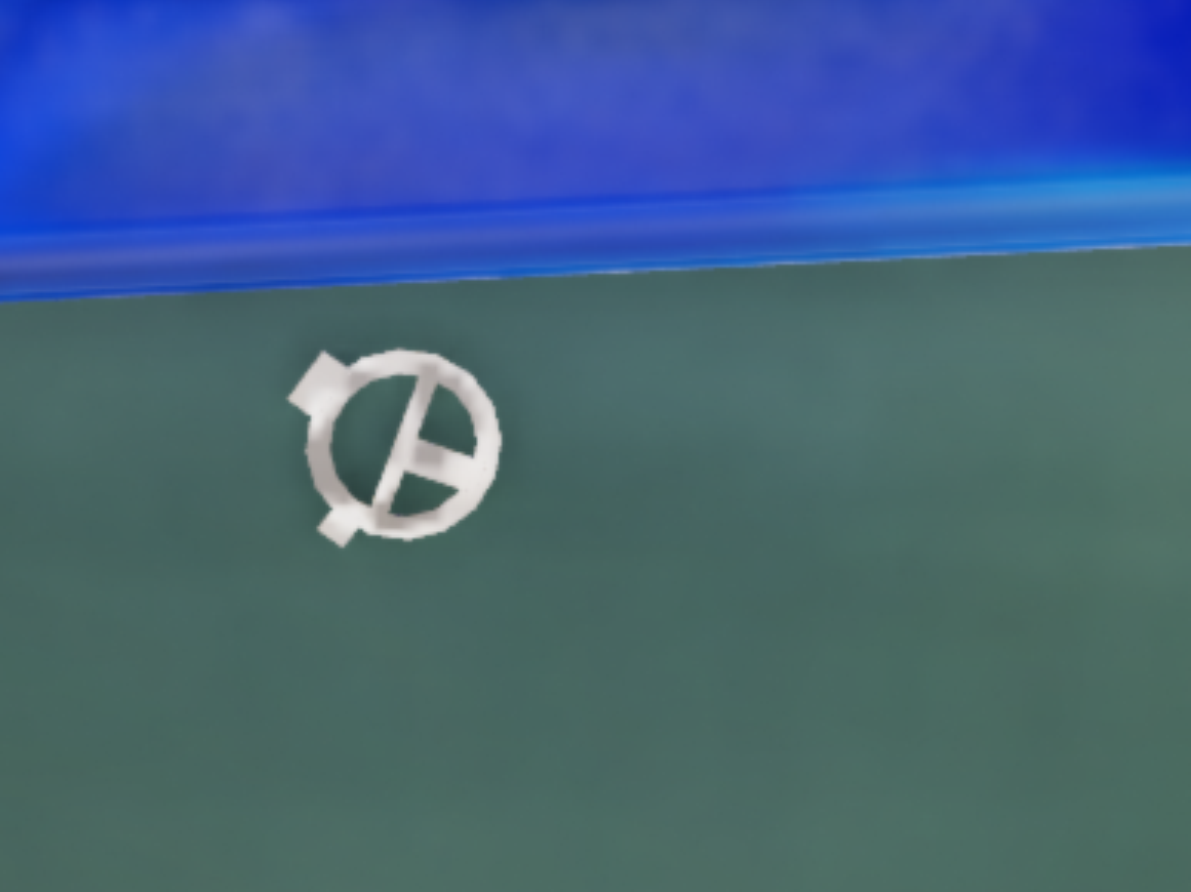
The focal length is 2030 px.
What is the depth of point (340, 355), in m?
0.173
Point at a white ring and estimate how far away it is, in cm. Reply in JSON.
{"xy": [315, 395], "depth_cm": 17.2}
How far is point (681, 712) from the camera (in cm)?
18.3
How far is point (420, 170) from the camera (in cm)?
13.0
